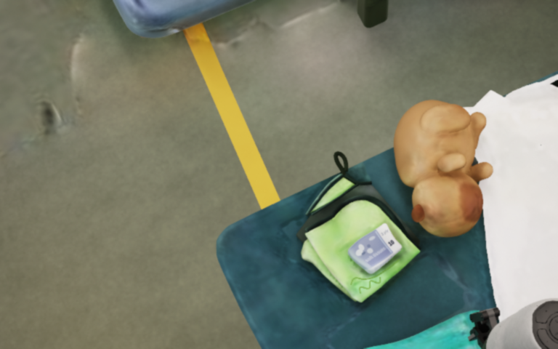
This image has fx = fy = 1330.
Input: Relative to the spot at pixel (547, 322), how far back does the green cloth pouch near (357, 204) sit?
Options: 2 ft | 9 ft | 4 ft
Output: 2 ft
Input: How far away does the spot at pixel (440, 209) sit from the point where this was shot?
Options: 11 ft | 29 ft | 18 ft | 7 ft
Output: 7 ft
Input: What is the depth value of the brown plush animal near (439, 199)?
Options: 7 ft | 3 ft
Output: 7 ft
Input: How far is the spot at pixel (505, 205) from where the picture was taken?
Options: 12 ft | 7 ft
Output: 7 ft
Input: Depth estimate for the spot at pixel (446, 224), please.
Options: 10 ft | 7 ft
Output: 7 ft
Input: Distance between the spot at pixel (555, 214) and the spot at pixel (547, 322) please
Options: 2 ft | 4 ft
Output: 2 ft
